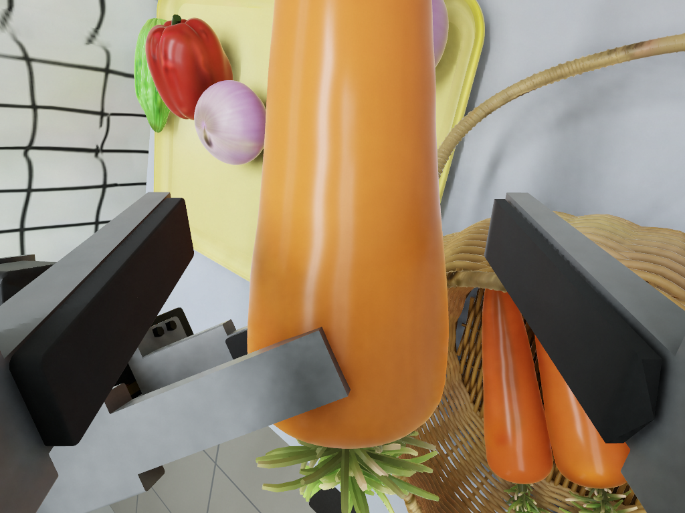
closer to camera (the red bell pepper at (190,69) vs the orange carrot at (368,259)): orange carrot
depth offset the spot at (200,369) relative to the spot at (169,269) (inches): 2.7
farther-by the purple onion at (223,117) vs the spot at (402,487) (inches): 11.7
camera-to-spot at (502,431) distance (inches): 11.6
est. distance the red bell pepper at (190,69) to the purple onion at (223,117) (inches): 2.7
the spot at (194,99) depth estimate (inches): 17.6
